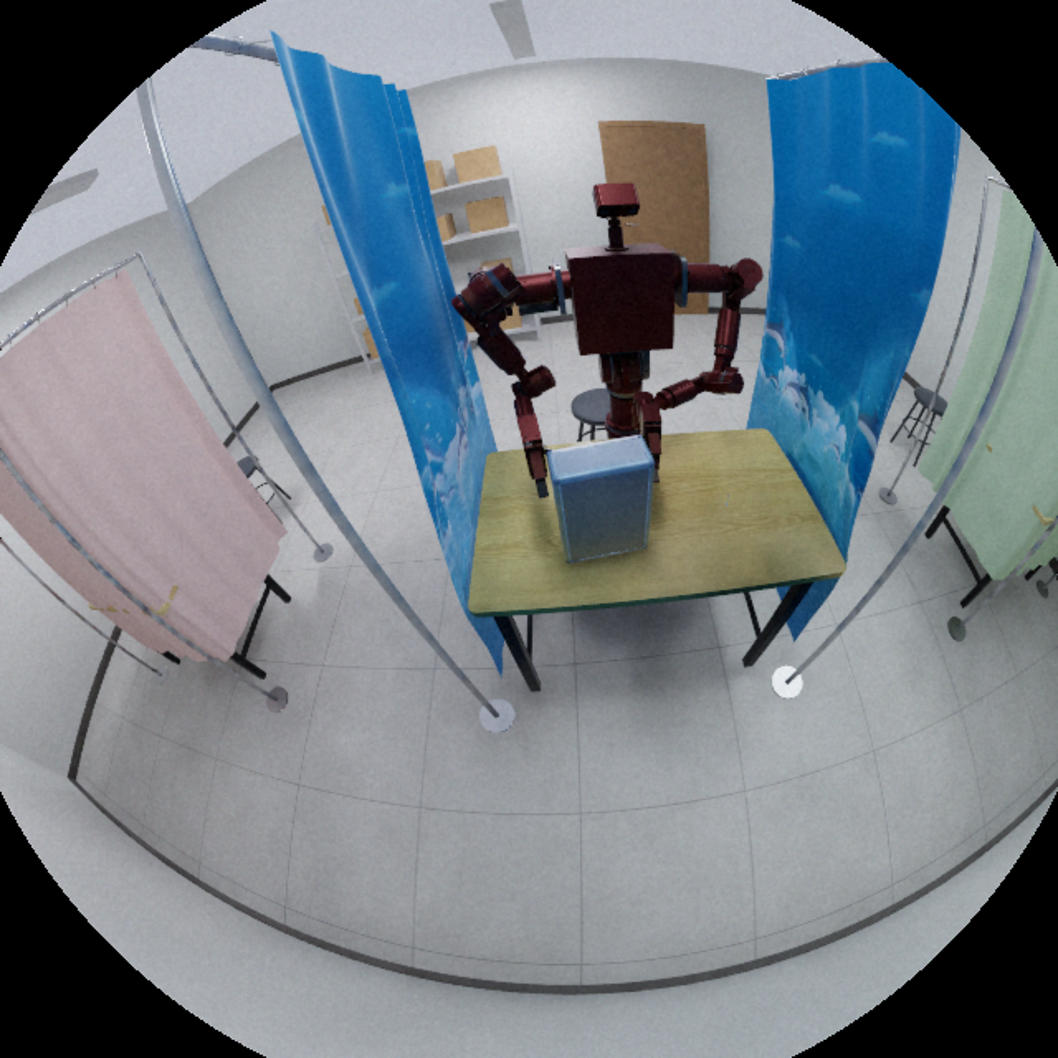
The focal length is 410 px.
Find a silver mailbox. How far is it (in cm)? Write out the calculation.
Pixel: (607, 519)
Edge pixels: (555, 507), (652, 490)
Span in pixels = sqrt((652 - 555)^2 + (507 - 490)^2) = 98 px
Physical span ≈ 21.0 cm
Depth = focal length * physical span / span in pixels = 410 * 21.0 / 98 = 87.9 cm
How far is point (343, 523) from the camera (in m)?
0.612
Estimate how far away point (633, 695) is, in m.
1.442
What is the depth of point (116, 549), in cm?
93.2
